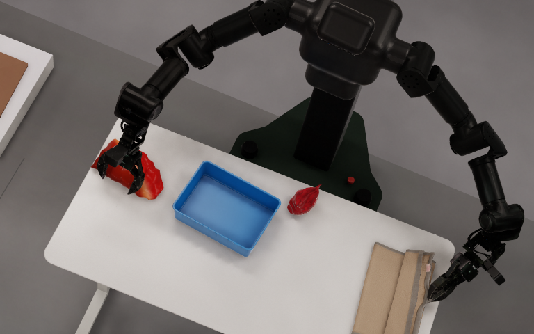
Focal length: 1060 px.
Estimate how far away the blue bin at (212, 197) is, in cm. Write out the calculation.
Real size ≈ 29.0 cm
Edges: (185, 185), (264, 229)
Size in the image = √((264 - 185)² + (229 - 185)²) = 90 px
Depth = focal length · real size / size in the image = 1060 · 29.0 / 90 = 341.6 cm
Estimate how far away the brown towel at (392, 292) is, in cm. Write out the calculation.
Real size ≈ 21.1 cm
Edges: (363, 285), (429, 302)
Size in the image = √((429 - 363)² + (302 - 285)²) = 68 px
Depth = focal length · real size / size in the image = 1060 · 21.1 / 68 = 328.9 cm
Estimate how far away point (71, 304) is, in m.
4.026
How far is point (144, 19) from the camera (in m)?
4.738
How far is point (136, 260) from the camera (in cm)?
329.1
